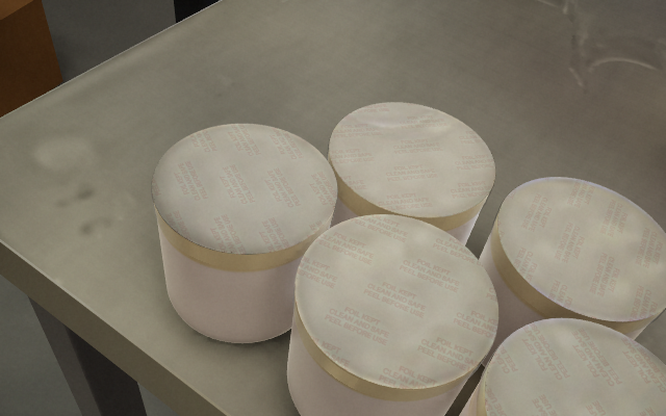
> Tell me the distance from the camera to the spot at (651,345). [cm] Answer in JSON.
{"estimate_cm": 28.0}
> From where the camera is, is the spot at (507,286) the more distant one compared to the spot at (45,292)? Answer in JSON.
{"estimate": false}
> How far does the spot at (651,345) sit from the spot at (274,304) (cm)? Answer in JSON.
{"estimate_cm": 16.7}
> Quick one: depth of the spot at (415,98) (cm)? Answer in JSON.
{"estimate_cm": 37.9}
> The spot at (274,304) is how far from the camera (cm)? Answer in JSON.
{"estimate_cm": 23.7}
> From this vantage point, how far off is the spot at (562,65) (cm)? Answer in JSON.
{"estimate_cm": 42.0}
